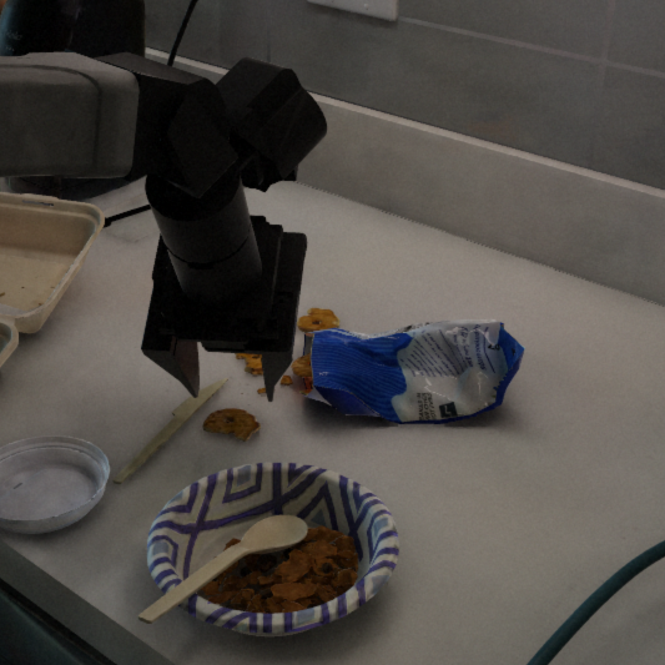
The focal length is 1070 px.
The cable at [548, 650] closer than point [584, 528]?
Yes

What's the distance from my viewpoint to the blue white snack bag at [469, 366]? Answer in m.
0.825 metres

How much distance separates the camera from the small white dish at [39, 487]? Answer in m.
0.741 metres

